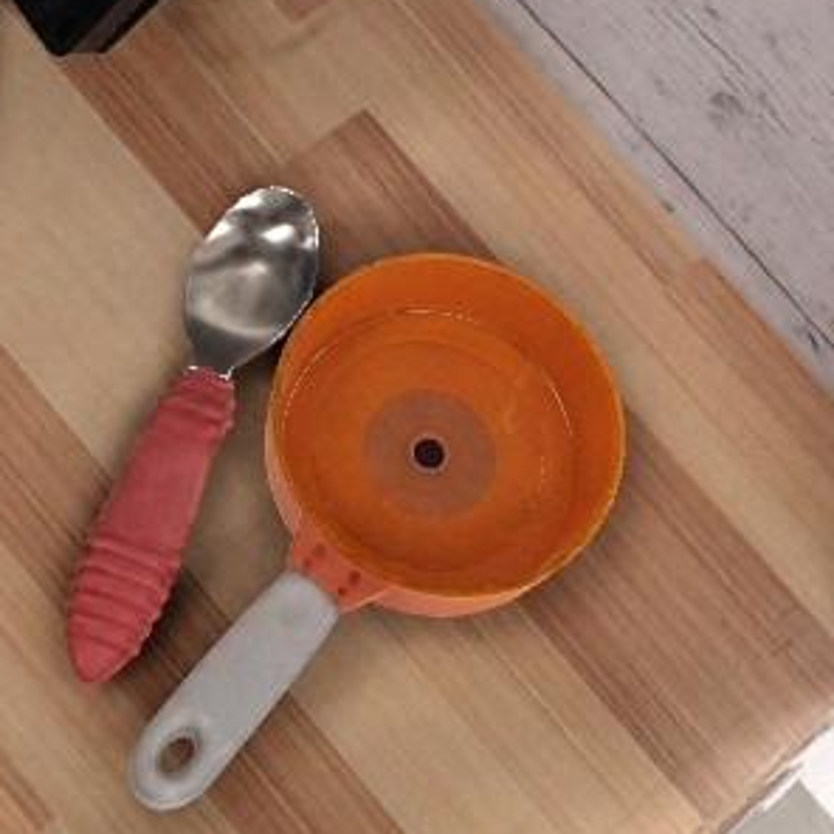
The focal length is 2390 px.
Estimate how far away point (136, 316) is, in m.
0.603
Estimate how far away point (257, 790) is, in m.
0.563
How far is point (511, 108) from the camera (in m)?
0.658
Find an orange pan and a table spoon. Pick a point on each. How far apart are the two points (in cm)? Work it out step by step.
Orange pan: pixel (466, 466), depth ≈ 60.7 cm
Table spoon: pixel (122, 548), depth ≈ 56.3 cm
Offset across the image ≈ 8.2 cm
Depth offset = 60.7 − 56.3 = 4.4 cm
Straight-line distance = √(offset across the image² + depth offset²) = √(8.2² + 4.4²) = 9.3 cm
